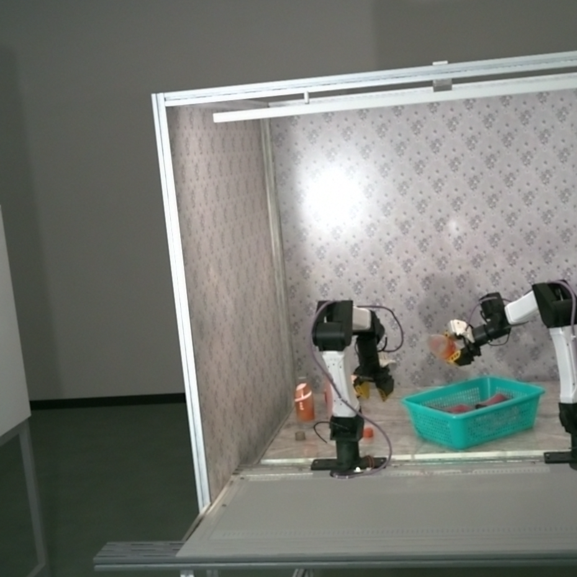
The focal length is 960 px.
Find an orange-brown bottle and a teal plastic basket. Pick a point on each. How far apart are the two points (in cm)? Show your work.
Orange-brown bottle: pixel (301, 402), depth: about 290.2 cm
Teal plastic basket: pixel (527, 406), depth: about 276.9 cm
Offset across the image: about 65.7 cm
Depth offset = 290.2 - 276.9 = 13.3 cm
Distance = sqrt(offset across the image^2 + depth offset^2) = sqrt(65.7^2 + 13.3^2) = 67.0 cm
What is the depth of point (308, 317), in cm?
331.7
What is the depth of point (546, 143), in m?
3.08
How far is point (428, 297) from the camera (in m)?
3.24
